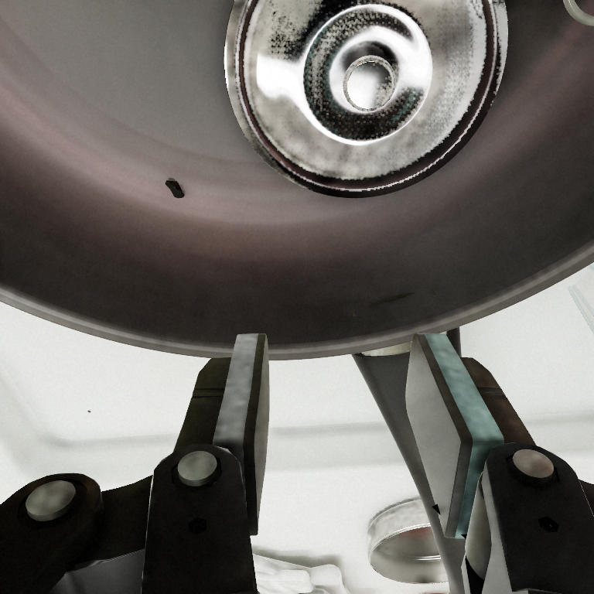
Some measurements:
**Question:** Does the camera see the surface at column 403, row 59 from a shorter distance than the surface at column 124, row 189?
**Answer:** Yes

**Question:** Camera-to-surface at column 322, row 281 range? (Unit: centimeters) A rough figure will do. Digits only.
**Answer:** 21

**Question:** Is it the surface at column 35, row 471 or the surface at column 559, row 160 that's closer to the camera?
**Answer:** surface at column 559, row 160

